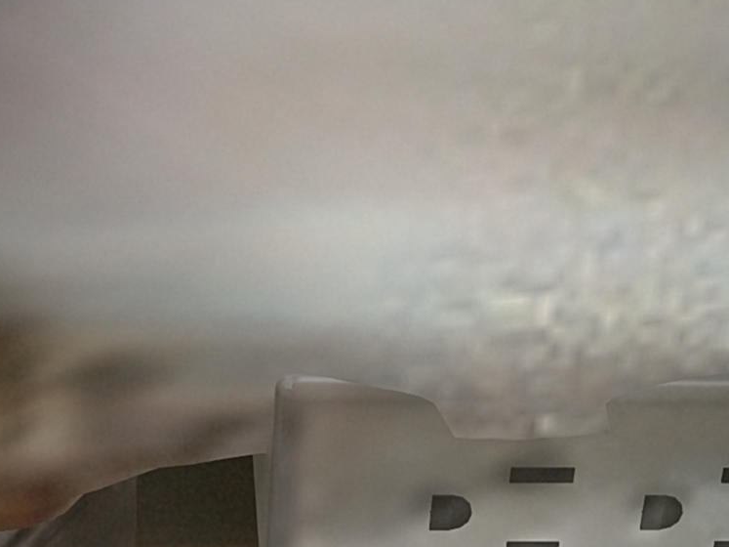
Input: Depth to point (226, 84), please.
Output: 9.5 in from the camera.
Input: How far away from the viewer does point (573, 422) sit?
Output: 11.1 in.
Input: Who's closer to the camera, point (132, 493) or point (567, 6)?
Output: Looks like point (567, 6).
Input: What depth does the camera see point (252, 308) at?
Output: It's about 10.5 in away.
Input: Tell me the distance from the viewpoint to point (658, 367).
Output: Estimated at 11.0 in.
Input: What depth does the camera see point (380, 532) at?
Output: Estimated at 11.3 in.
Input: how far is point (567, 6) from point (226, 84) in real life
Output: Approximately 1.9 in.
